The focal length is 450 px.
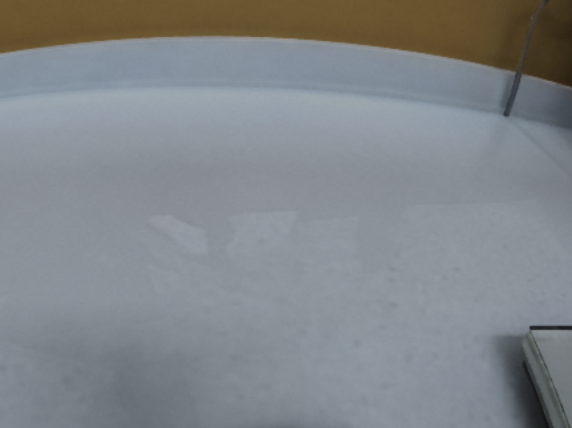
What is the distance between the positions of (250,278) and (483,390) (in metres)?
0.124

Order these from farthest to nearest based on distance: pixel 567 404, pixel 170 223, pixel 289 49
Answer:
1. pixel 289 49
2. pixel 170 223
3. pixel 567 404

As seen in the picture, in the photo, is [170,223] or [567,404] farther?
[170,223]

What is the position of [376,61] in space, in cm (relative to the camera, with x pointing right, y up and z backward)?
(9.8, 16.3, -45.4)

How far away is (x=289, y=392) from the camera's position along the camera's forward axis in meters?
0.167

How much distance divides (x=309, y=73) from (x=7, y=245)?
0.344 m

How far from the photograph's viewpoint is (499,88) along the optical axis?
47.2cm

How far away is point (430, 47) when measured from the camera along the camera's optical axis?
461 mm

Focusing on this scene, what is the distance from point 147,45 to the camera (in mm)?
428

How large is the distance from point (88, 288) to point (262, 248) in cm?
9.4

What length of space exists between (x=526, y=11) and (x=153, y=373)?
0.522m

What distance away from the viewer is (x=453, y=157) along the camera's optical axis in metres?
0.363

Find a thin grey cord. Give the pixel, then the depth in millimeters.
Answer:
(535,16), 390 millimeters

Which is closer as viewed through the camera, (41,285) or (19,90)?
(41,285)

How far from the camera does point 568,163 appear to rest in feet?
1.307

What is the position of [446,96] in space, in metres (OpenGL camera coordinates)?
(0.183, 0.137, -0.479)

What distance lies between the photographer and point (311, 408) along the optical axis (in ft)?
0.531

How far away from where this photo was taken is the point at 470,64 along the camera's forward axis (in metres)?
0.457
